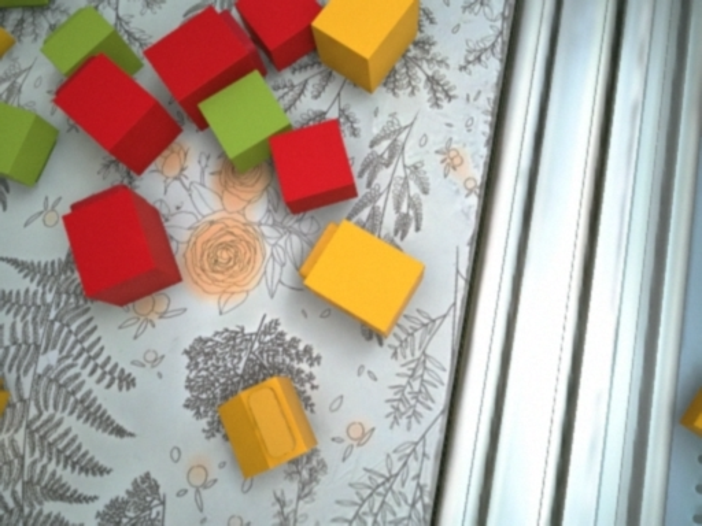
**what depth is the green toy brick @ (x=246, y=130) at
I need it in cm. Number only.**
26.1

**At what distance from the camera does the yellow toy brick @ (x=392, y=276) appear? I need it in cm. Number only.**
23.3

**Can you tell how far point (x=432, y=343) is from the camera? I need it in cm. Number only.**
25.8

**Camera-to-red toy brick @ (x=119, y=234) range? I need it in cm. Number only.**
24.8

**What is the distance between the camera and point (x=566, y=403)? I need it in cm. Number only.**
25.8

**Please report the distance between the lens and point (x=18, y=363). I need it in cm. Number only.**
27.4

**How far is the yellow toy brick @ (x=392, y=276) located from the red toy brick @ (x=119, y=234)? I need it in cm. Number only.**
11.7

